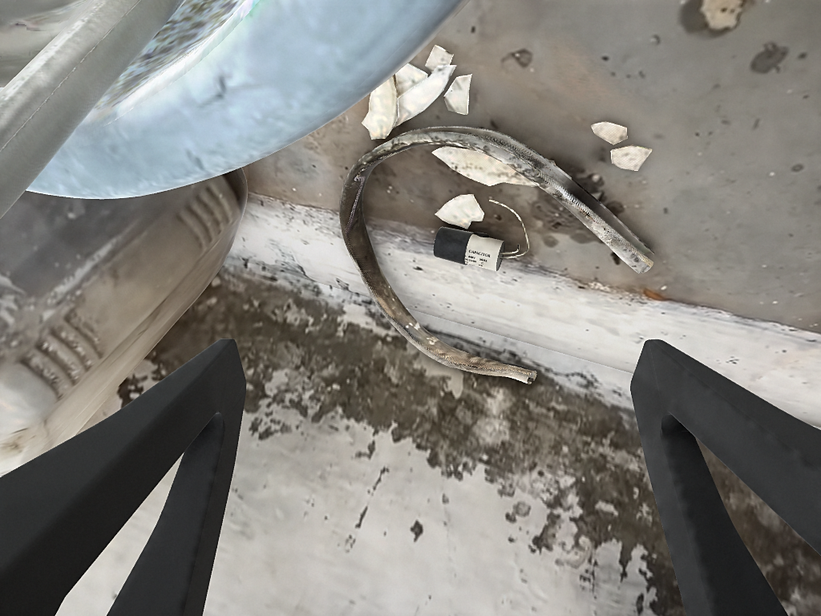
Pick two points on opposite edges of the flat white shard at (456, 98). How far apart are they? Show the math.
True span ≈ 2.7 cm
Edge pixels: (455, 112), (458, 76)
Apparent span = √((458 - 455)² + (112 - 76)²) = 36 px
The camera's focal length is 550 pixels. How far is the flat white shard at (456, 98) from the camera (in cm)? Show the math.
Depth = focal length × true span / apparent span = 550 × 2.7 / 36 = 41.2 cm
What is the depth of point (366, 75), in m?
0.124
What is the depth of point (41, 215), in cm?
39.1
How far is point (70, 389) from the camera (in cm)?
39.3
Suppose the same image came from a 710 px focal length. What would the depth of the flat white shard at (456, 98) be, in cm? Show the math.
Depth = focal length × true span / apparent span = 710 × 2.7 / 36 = 53.3 cm
